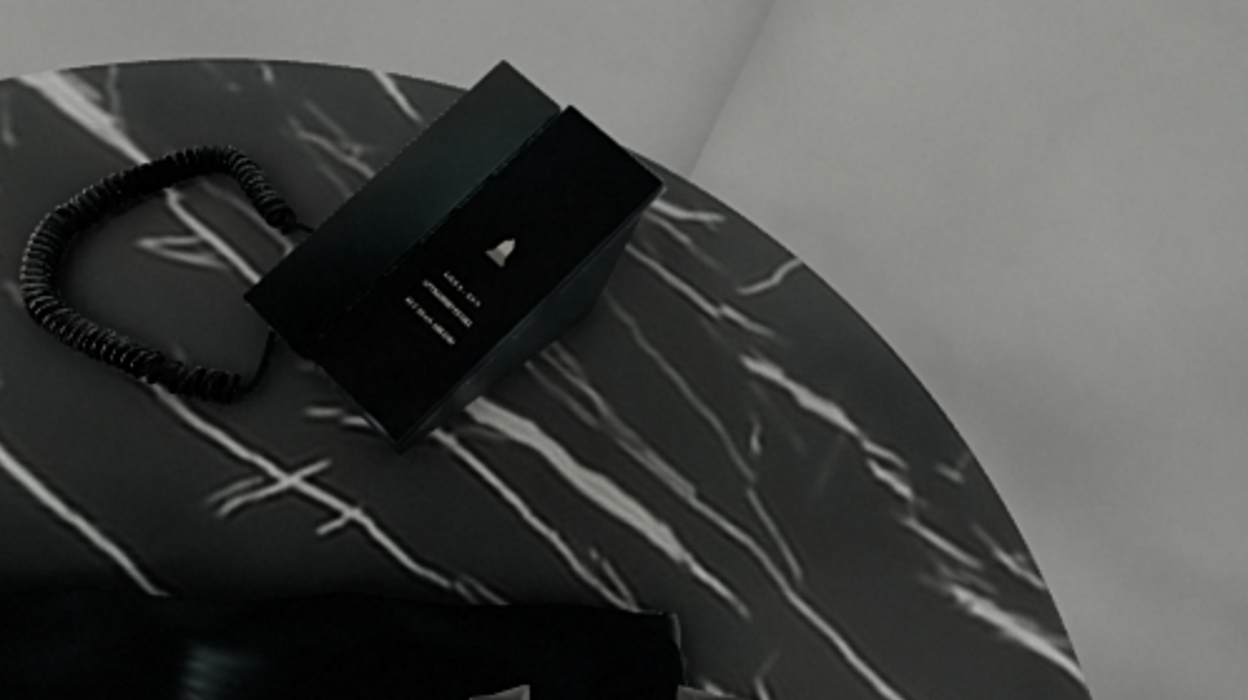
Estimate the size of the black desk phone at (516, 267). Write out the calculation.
Actual size ≈ 19.4 cm
Opposite edges: (359, 414), (635, 157)
Apparent size = sqrt((635 - 359)^2 + (414 - 157)^2) = 377 px
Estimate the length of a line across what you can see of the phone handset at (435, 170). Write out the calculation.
Actual size ≈ 18.9 cm
Opposite edges: (273, 328), (529, 80)
Apparent size = sqrt((529 - 273)^2 + (328 - 80)^2) = 356 px
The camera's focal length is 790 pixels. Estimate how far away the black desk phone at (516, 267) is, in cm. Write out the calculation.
Distance = focal length * actual size / apparent size = 790 * 19.4 / 377 = 40.7 cm
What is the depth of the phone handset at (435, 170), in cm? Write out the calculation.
Distance = focal length * actual size / apparent size = 790 * 18.9 / 356 = 41.9 cm
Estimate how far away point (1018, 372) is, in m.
0.700
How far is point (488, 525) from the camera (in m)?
0.400
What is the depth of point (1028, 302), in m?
0.680
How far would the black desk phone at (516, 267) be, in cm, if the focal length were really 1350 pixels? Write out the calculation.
Distance = focal length * actual size / apparent size = 1350 * 19.4 / 377 = 69.5 cm
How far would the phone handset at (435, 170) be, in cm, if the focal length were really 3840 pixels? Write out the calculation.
Distance = focal length * actual size / apparent size = 3840 * 18.9 / 356 = 203.9 cm
